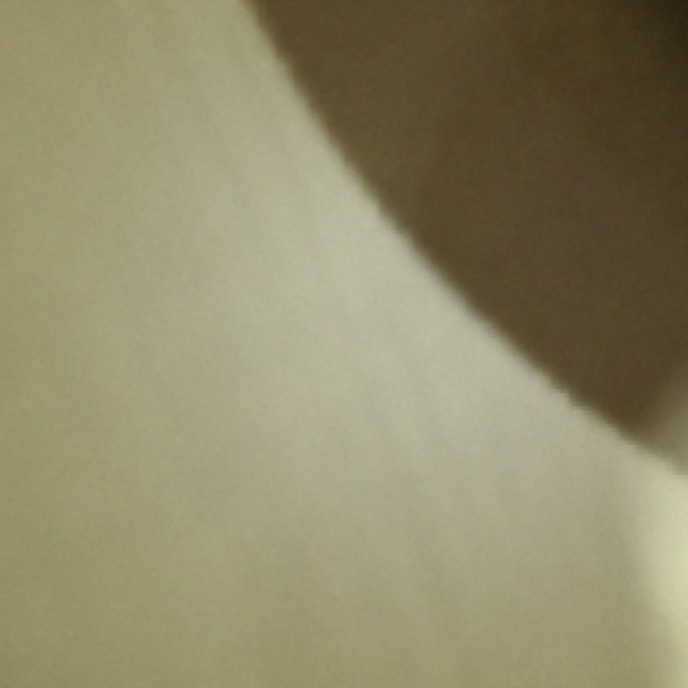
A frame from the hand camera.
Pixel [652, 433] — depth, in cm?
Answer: Close to 18.2 cm.
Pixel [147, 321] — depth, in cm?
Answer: Close to 15.8 cm.
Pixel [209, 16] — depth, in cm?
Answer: Close to 16.5 cm.
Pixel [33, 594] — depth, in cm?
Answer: Close to 15.1 cm.
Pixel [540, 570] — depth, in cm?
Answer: Close to 17.4 cm.
